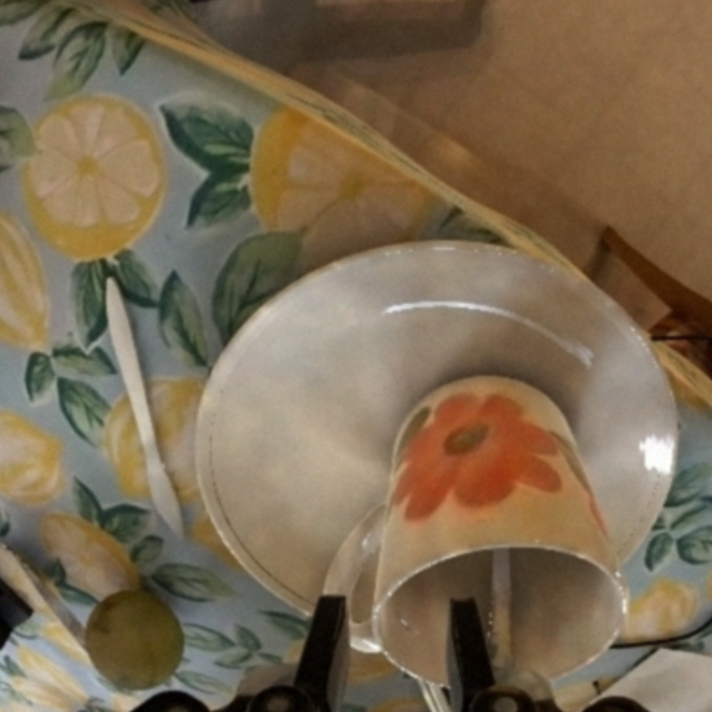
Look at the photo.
Let me know the depth of the knife at (118, 335). Roughly is fine. Tell me briefly. 23 centimetres.
How far is the surface at (69, 277) away from the green fruit at (145, 647)? Roughly is fine. Tell me briefly. Estimated: 21 centimetres.
am i right that the surface at (673, 326) is further from camera than the surface at (69, 277)
Write 1 for yes and 0 for no. 1
So how far away from us is the green fruit at (145, 647) in this picture? Roughly is fine. Tell me briefly. I'd estimate 26 centimetres.
Which is the more distant of the surface at (26, 396) and the surface at (373, 318)? Tell me briefly. The surface at (26, 396) is deeper.
For this image, is the surface at (523, 344) less than 33 centimetres away from the camera? Write 1 for yes and 0 for no. 1
whats closer to the camera the surface at (356, 613) or the surface at (212, 631)
Tell me briefly. Closer: the surface at (356, 613)
